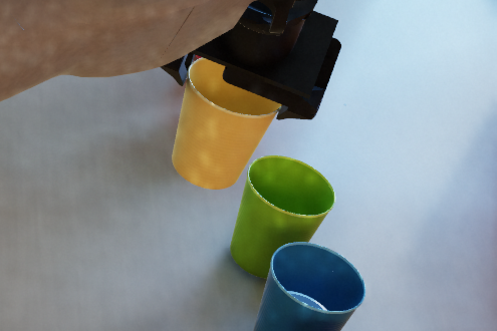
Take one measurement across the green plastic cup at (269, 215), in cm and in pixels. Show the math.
Physical span ≈ 10.1 cm
Edge pixels: (236, 263), (307, 164)
Apparent span = √((307 − 236)² + (263 − 164)²) = 122 px
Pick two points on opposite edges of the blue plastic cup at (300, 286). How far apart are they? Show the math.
Physical span ≈ 7.7 cm
Edge pixels: (265, 286), (365, 286)
Apparent span = 365 − 265 = 100 px
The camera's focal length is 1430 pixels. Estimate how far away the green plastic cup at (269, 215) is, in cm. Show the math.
Distance from the camera = focal length × physical span / apparent span = 1430 × 10.1 / 122 = 118.4 cm
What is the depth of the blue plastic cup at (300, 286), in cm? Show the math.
Distance from the camera = focal length × physical span / apparent span = 1430 × 7.7 / 100 = 110.1 cm
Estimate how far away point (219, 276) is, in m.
1.18
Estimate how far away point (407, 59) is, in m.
1.55
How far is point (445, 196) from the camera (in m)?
1.37
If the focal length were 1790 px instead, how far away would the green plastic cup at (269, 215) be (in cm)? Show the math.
Distance from the camera = focal length × physical span / apparent span = 1790 × 10.1 / 122 = 148.2 cm
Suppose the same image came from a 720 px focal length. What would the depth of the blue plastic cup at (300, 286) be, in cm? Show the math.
Distance from the camera = focal length × physical span / apparent span = 720 × 7.7 / 100 = 55.4 cm
